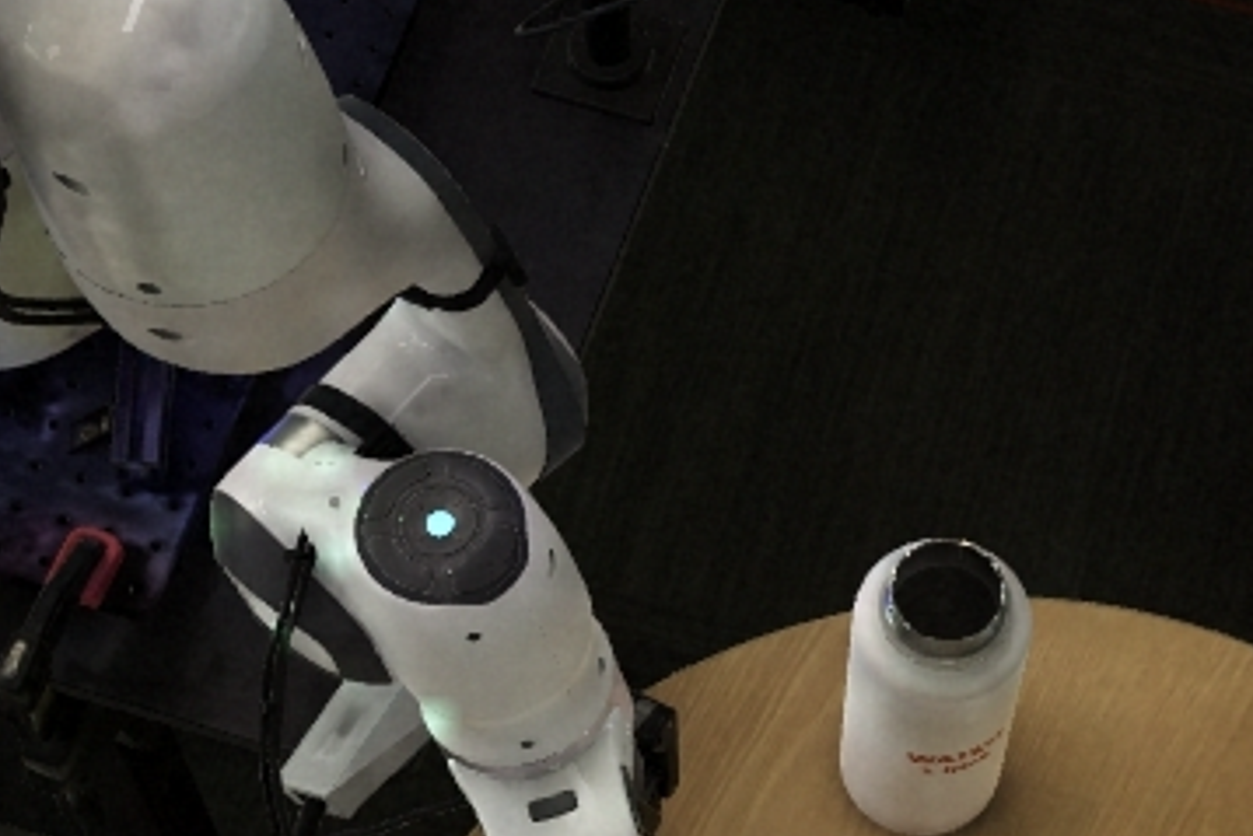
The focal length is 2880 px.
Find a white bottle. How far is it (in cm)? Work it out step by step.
Location: (901, 708)
Endpoints: (847, 673), (1017, 701)
Size in pixels = sqrt((1017 - 847)**2 + (701 - 673)**2) = 172 px
Real size ~ 8.9 cm
Depth = focal length * real size / size in pixels = 2880 * 8.9 / 172 = 149.0 cm
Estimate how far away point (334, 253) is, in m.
1.018
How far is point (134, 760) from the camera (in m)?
1.825
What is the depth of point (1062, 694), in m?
1.656
